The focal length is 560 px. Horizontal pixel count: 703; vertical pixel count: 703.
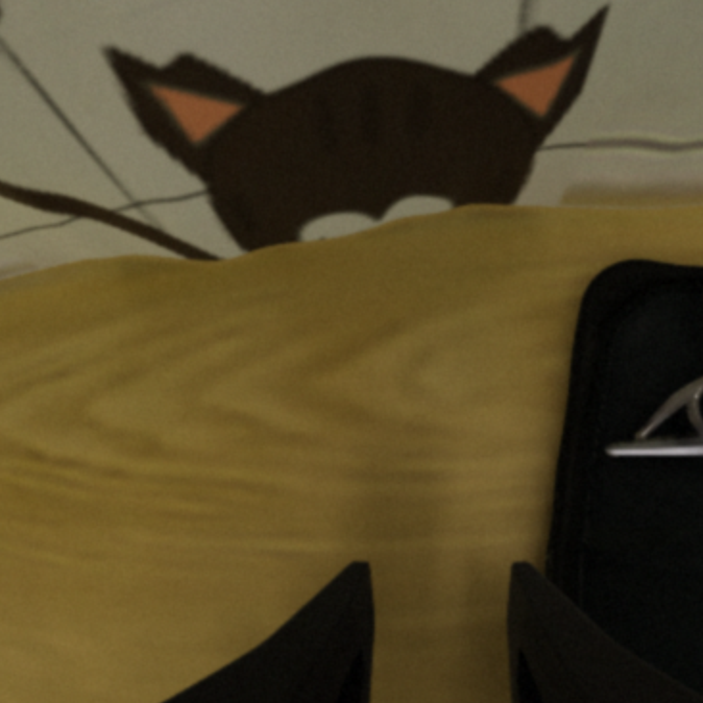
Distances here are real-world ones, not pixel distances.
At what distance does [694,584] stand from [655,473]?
0.04 m

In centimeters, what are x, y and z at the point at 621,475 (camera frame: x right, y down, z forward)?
(8.2, 3.8, 15.5)

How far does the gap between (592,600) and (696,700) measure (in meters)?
0.11

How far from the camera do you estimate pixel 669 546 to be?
14.1 cm

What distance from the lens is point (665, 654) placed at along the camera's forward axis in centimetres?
11.7

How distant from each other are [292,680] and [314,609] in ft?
0.06

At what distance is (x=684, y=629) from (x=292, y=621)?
124 mm

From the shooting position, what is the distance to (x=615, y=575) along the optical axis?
139mm

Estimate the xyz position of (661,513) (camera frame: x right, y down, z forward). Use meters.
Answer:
(0.094, 0.050, 0.147)

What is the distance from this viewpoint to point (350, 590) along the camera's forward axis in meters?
0.07

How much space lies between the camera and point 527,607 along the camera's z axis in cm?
6.6

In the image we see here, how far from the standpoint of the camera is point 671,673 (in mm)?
112

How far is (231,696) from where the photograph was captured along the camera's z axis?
4.4cm

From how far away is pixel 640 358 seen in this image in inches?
6.52

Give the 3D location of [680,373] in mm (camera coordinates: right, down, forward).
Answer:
(108, 6, 161)

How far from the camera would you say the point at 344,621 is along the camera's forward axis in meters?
0.07
